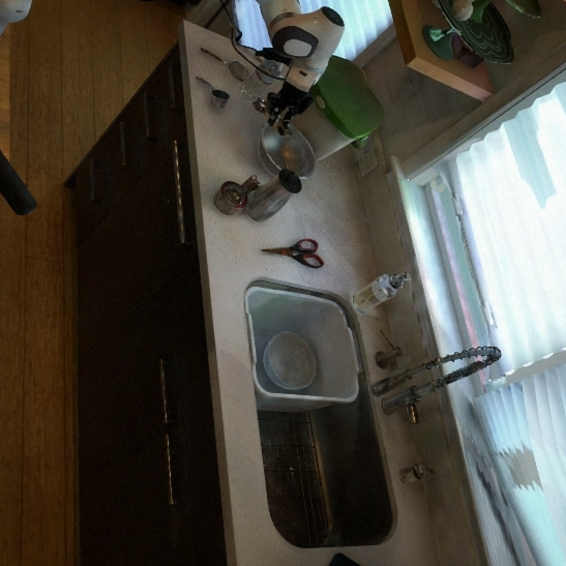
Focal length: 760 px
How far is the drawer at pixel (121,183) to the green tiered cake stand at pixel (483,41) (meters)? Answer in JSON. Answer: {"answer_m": 1.20}
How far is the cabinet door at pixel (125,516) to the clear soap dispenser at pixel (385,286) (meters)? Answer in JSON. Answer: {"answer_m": 0.94}
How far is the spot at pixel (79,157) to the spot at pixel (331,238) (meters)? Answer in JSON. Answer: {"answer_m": 1.25}
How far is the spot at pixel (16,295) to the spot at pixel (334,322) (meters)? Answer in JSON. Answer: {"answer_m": 1.11}
